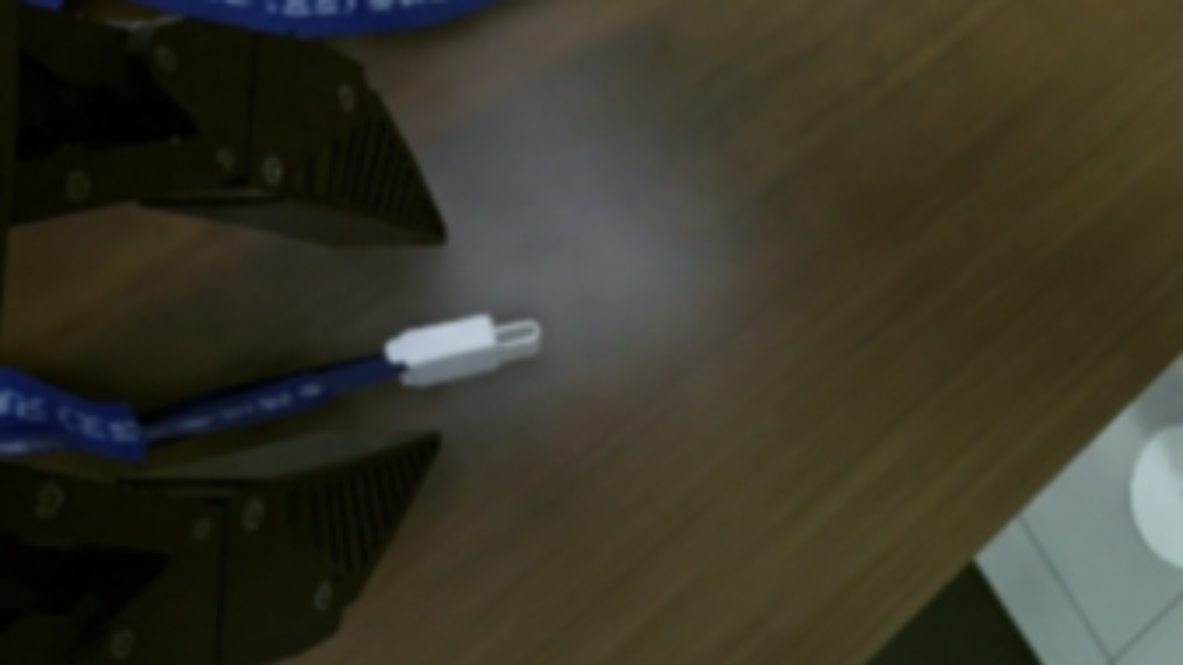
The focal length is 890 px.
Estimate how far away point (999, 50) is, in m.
0.327
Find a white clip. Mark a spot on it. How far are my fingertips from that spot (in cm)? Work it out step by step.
Where the fingertips would meet: at (386, 337), depth ≈ 20.3 cm
White clip: at (463, 358), depth ≈ 24.6 cm
Forward = object depth - fingertip depth = 24.6 - 20.3 = 4.3 cm
Right of the fingertips ≈ 0.5 cm
Down from the fingertips ≈ 1.2 cm
Straight-line distance = sqrt(forward^2 + right^2 + down^2) = sqrt(4.3^2 + 0.5^2 + 1.2^2) = 4.5 cm
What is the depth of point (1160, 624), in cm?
113.9
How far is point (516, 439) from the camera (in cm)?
26.8
